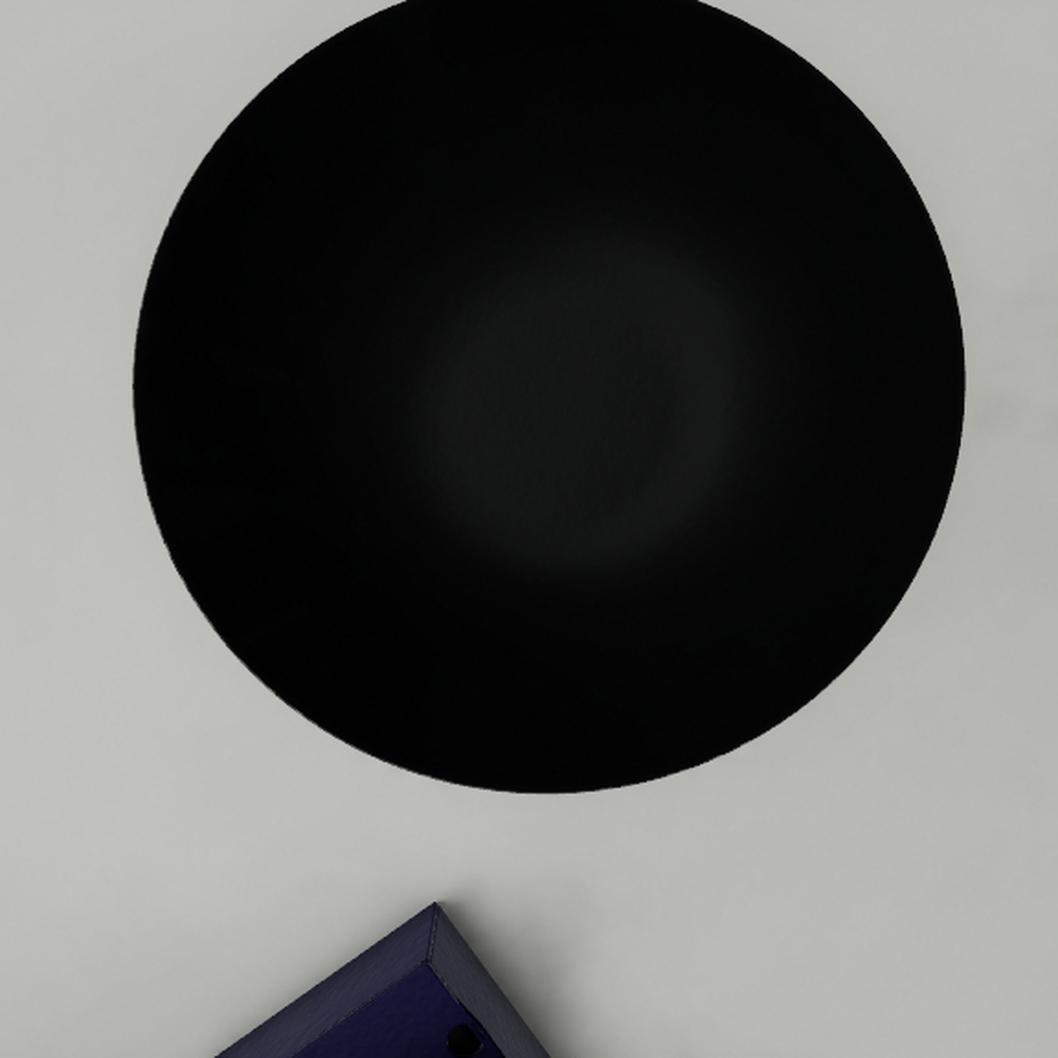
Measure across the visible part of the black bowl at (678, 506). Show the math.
Real size ≈ 17.4 cm
Edges: (132, 396), (963, 396)
Size in pixels = 963 - 132 = 831 px
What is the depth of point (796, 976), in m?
0.24
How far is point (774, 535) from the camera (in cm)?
20.6
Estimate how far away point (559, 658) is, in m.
0.20
